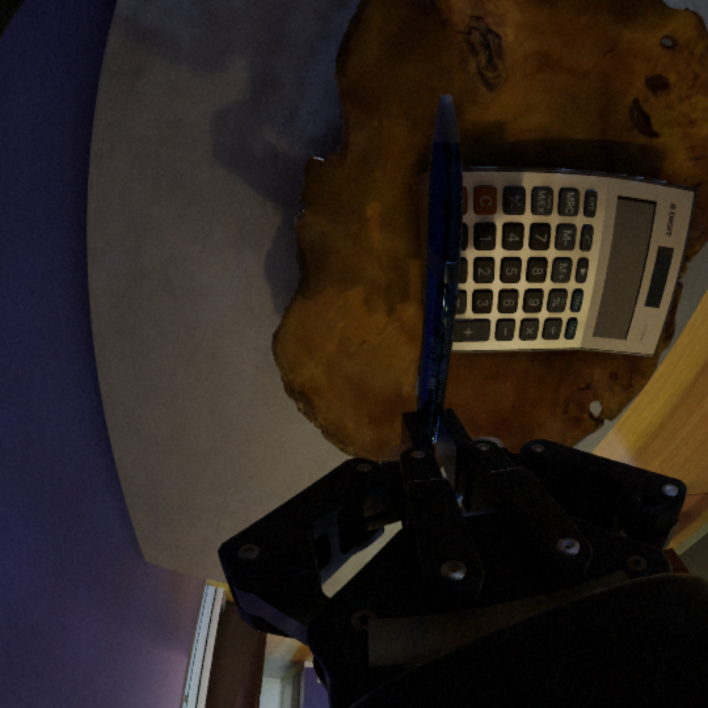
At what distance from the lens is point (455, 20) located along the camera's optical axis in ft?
0.34

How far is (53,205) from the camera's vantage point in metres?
0.17

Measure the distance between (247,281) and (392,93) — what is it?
5.20 inches

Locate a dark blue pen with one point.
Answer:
(443, 189)

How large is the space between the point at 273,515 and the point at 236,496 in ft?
0.93

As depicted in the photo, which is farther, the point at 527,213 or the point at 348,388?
the point at 348,388

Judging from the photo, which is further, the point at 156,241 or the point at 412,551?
the point at 156,241

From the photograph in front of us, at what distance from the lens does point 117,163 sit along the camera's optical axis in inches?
6.68

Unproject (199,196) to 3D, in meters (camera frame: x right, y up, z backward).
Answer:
(-0.084, 0.085, -0.185)

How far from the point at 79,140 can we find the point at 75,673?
466 mm

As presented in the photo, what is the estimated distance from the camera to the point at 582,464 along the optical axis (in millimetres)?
101

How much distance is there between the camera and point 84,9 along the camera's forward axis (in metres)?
0.11

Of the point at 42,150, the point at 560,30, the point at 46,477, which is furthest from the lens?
the point at 46,477

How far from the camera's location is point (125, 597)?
380mm

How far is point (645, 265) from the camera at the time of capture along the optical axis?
0.16m

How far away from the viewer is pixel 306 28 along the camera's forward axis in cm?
13.6

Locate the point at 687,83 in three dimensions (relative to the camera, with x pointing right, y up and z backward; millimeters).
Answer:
(163, 128, -102)

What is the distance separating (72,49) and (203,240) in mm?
144
